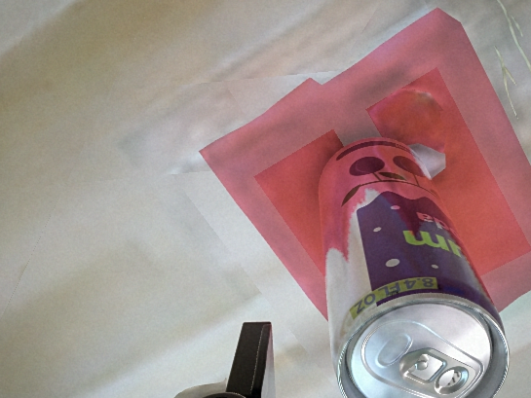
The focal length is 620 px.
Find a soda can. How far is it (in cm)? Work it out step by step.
Pixel: (425, 378)
Edges: (327, 306), (473, 263)
Span in the image = sqrt((473 - 327)^2 + (306 - 263)^2) = 152 px
Real span: about 4.8 cm
Distance = focal length * real span / span in the image = 620 * 4.8 / 152 = 19.6 cm
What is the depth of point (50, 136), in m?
0.288
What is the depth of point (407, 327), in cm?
17.7
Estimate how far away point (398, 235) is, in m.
0.199
